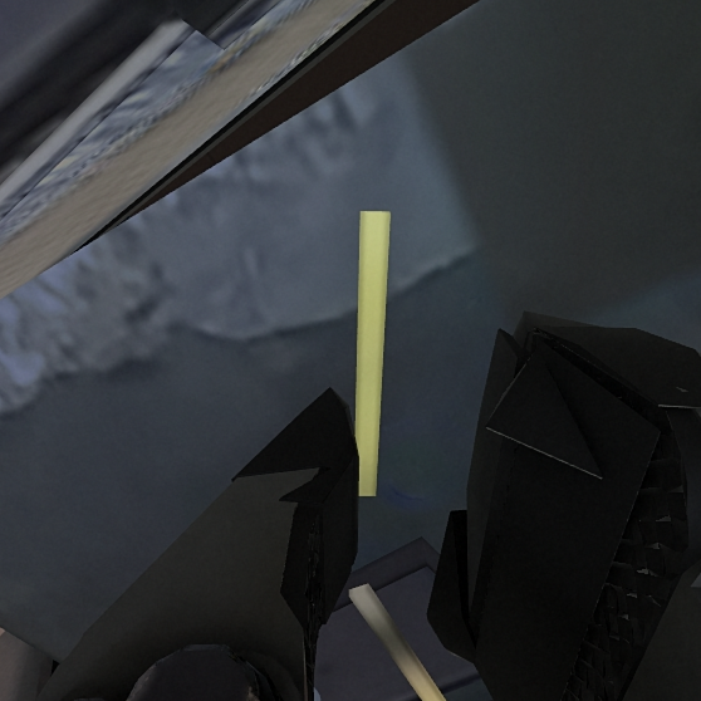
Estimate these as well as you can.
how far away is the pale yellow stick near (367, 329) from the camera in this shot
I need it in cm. Somewhere near 8.9 cm.
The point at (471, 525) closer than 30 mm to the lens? no
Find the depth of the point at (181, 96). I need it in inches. Around 4.2 in.
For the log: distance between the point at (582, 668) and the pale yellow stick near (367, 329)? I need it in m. About 0.061 m apart.
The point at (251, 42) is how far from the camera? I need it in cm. I'd estimate 10.7 cm.
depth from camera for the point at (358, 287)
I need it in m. Roughly 0.086 m from the viewpoint.
